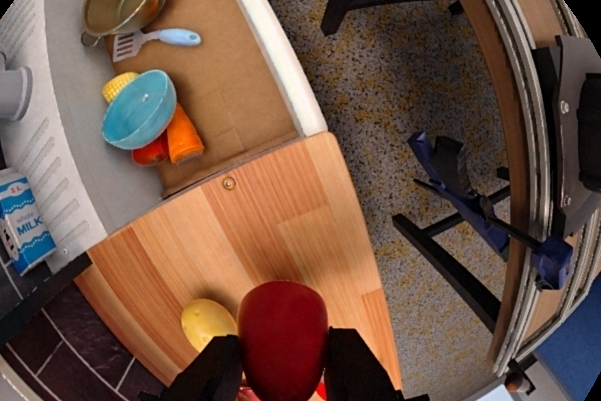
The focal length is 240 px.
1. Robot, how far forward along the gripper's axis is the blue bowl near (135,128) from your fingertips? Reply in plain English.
Close to 12.2 cm.
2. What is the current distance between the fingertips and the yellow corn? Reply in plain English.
I'd put it at 24.1 cm.
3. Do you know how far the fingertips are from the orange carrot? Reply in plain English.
It's 17.2 cm.
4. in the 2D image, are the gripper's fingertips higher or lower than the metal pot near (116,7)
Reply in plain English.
The gripper's fingertips are lower in the 2D image.
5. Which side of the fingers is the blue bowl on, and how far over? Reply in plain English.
My estimate is 13.4 cm left.
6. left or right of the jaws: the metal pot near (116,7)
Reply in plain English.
Left.
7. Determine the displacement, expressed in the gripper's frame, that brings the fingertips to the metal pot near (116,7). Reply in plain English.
Move 18.0 cm left, 24.6 cm up and 13.2 cm forward.
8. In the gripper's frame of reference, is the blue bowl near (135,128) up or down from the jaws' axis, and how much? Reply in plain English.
The up/down offset of the blue bowl near (135,128) from the tool axis, in the gripper's own frame, is 9.9 cm up.
